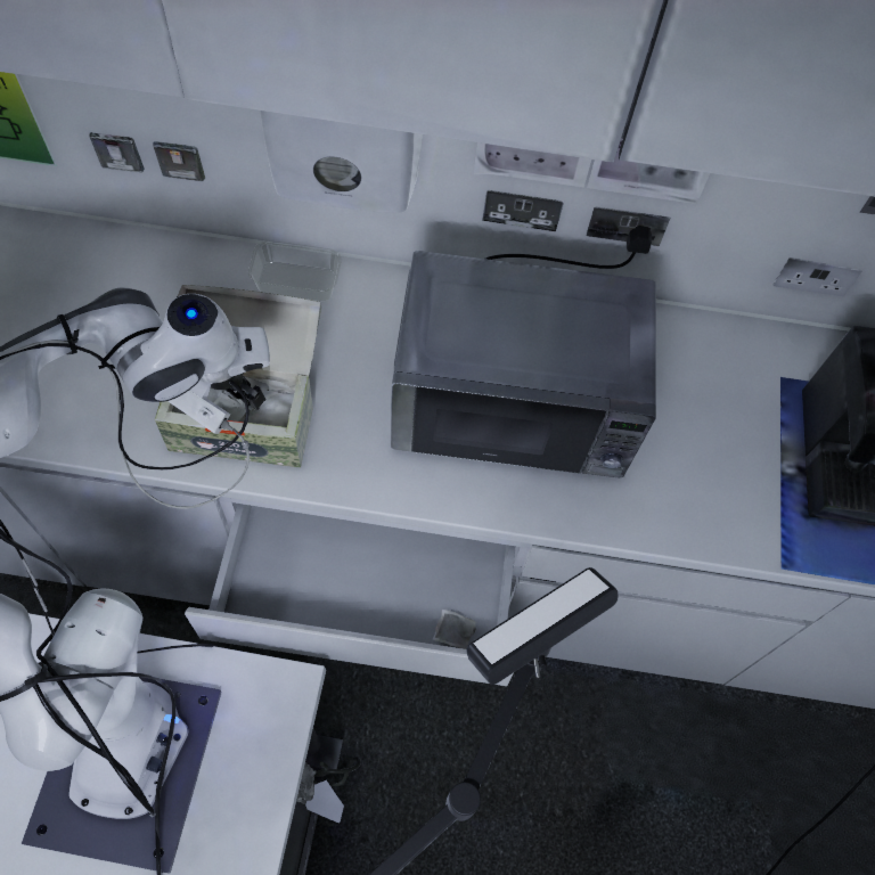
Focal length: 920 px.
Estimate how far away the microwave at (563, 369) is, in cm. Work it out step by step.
Physical span ≈ 43.7 cm
Edge pixels: (396, 349), (656, 381)
Span in pixels = sqrt((656 - 396)^2 + (381 - 349)^2) = 262 px
Distance from the camera = focal length * physical span / span in pixels = 920 * 43.7 / 262 = 153.5 cm
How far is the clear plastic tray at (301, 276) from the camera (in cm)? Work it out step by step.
Physical span ≈ 18.0 cm
Edge pixels: (250, 263), (338, 277)
Span in pixels = sqrt((338 - 250)^2 + (277 - 263)^2) = 89 px
Distance from the camera = focal length * physical span / span in pixels = 920 * 18.0 / 89 = 186.1 cm
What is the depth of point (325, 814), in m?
2.025
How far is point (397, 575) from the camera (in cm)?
181.4
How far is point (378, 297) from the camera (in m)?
1.895
